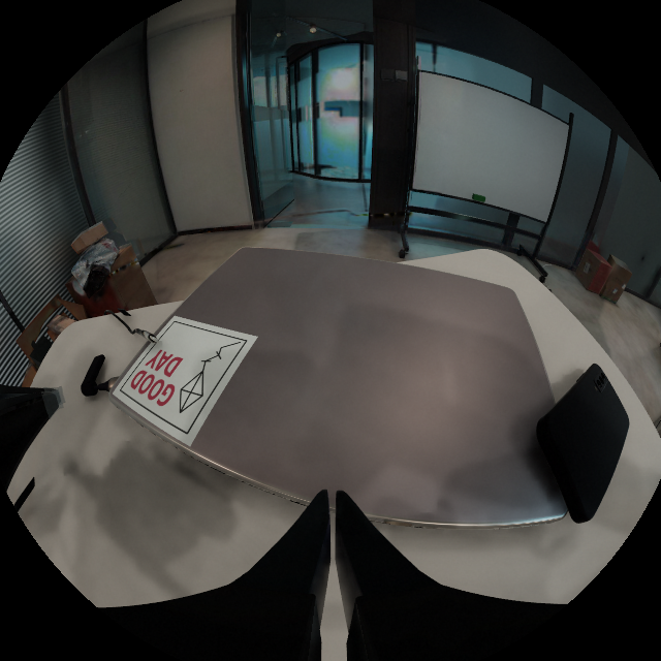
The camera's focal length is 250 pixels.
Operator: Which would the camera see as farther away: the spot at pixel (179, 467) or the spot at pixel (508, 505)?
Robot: The spot at pixel (179, 467)
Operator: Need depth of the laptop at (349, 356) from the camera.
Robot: About 160 millimeters
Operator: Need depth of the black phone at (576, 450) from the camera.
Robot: About 84 millimeters
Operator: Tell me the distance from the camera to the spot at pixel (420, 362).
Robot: About 156 millimeters
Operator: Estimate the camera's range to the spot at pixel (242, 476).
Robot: About 105 millimeters
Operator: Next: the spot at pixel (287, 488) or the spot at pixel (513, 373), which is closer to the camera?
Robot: The spot at pixel (287, 488)
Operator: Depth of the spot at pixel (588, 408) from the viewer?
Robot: About 106 millimeters
